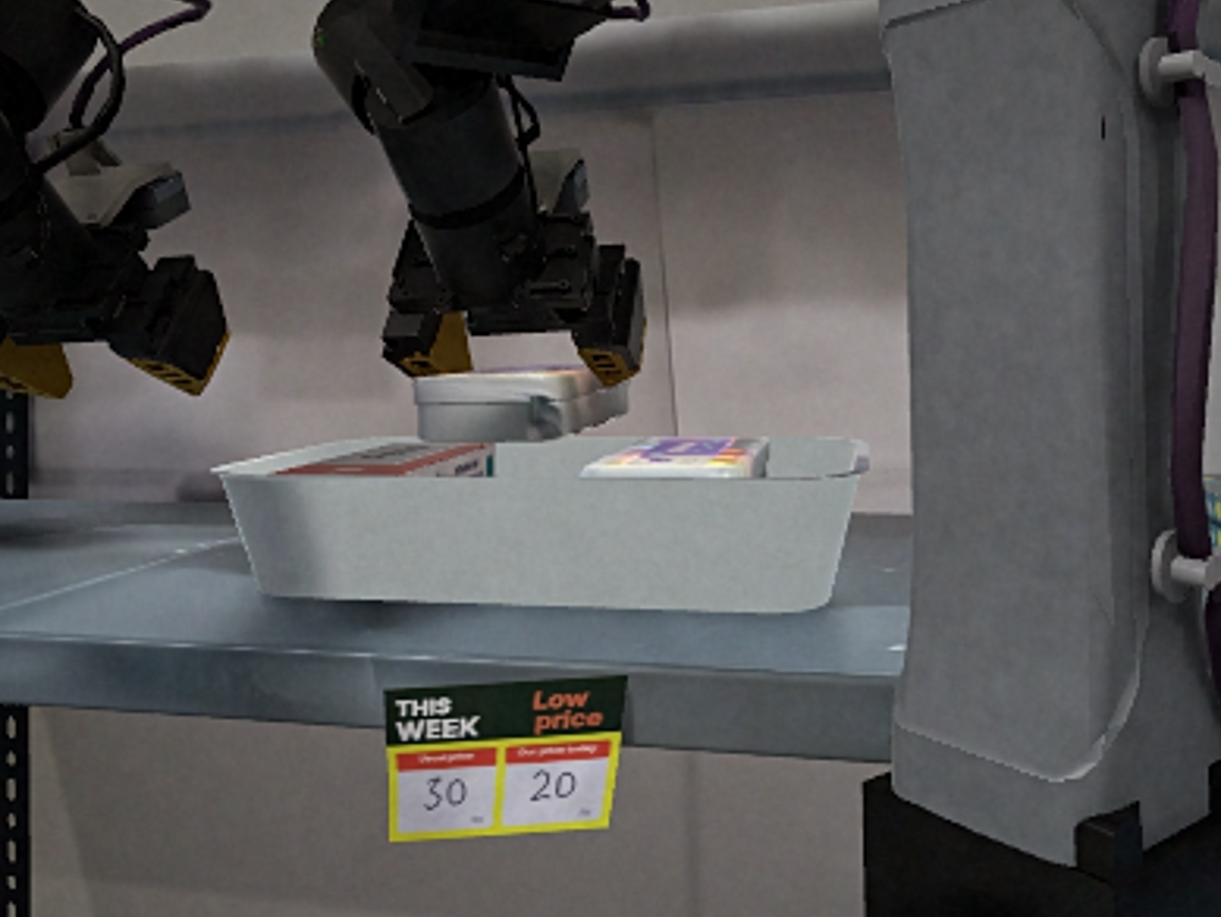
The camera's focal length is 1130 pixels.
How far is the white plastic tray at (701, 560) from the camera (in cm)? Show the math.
Physical span ≈ 29.4 cm
Edges: (236, 524), (846, 524)
Span in the image = 846 - 236 = 610 px
Distance from the camera = focal length · physical span / span in the image = 1130 · 29.4 / 610 = 54.5 cm
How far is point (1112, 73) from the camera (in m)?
0.23
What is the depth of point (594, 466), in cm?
53.0
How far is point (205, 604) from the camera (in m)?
0.55
